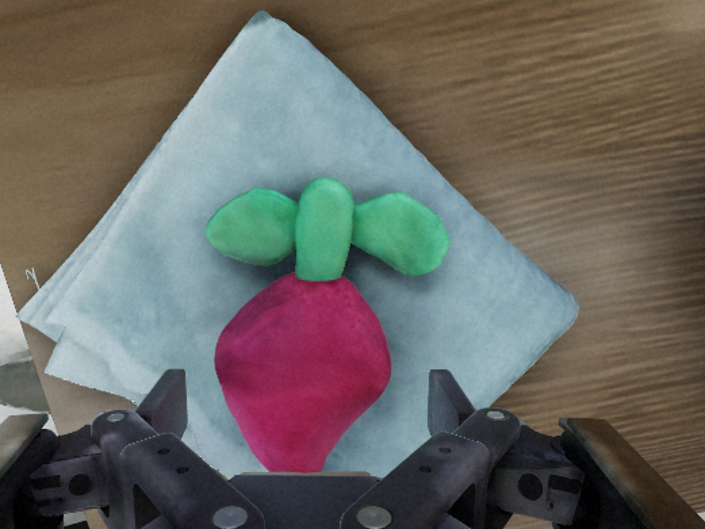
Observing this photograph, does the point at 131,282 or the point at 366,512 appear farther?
the point at 131,282

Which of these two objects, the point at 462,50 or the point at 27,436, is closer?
the point at 27,436

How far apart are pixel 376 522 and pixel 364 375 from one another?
8.8 centimetres

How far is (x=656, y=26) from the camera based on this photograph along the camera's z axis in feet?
0.741

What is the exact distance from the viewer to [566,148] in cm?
23.2

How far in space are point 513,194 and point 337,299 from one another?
10.0cm

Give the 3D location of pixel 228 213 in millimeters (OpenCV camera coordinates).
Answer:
(-46, -19, 190)

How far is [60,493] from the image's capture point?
12.0 centimetres

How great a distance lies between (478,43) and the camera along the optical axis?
22.1 centimetres

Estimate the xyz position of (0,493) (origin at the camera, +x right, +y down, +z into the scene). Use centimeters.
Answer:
(-7.2, 4.7, 10.0)

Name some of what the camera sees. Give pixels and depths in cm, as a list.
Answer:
- beetroot plushie [275,348]: 17.0 cm

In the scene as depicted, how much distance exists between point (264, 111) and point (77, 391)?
0.155 m

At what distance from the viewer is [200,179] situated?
0.195 metres

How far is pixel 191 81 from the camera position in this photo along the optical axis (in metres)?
0.213

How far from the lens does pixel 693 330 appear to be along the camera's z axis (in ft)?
0.827

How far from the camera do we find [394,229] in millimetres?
193

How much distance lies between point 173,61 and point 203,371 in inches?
5.06

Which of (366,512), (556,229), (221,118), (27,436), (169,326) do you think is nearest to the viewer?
(366,512)
